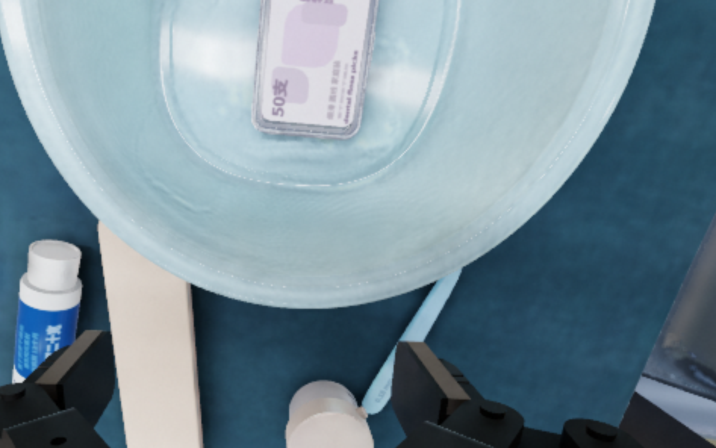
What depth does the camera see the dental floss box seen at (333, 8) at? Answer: 26.4 centimetres.
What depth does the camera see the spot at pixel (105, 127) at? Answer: 22.0 centimetres.
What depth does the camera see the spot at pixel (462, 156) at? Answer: 28.3 centimetres.
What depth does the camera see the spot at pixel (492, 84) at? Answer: 28.5 centimetres.
